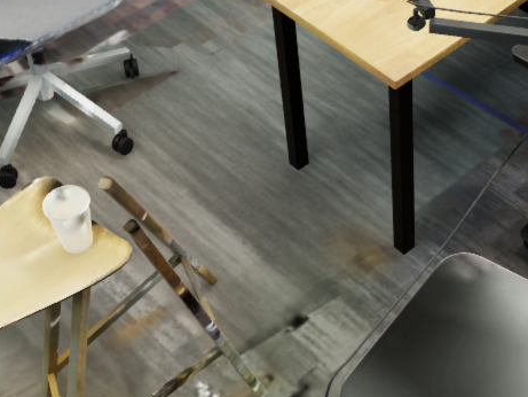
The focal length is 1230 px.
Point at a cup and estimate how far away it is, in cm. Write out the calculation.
Pixel: (70, 199)
Opposite edges: (65, 186), (69, 252)
Apparent size = √((69 - 65)² + (252 - 186)²) = 66 px
True size ≈ 13.7 cm
Distance = focal length · true size / apparent size = 1230 · 13.7 / 66 = 255.3 cm
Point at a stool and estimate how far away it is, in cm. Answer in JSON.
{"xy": [16, 250], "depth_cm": 256.0}
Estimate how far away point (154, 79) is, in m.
4.025
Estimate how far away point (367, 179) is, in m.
3.655
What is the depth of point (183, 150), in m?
3.776
